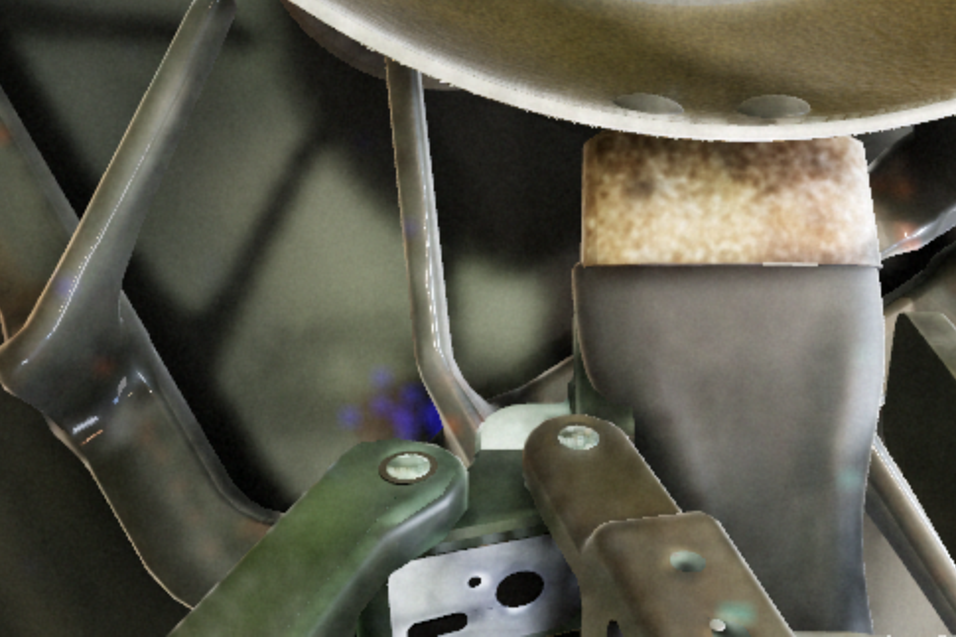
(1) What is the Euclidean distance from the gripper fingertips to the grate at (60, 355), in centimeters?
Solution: 10.9
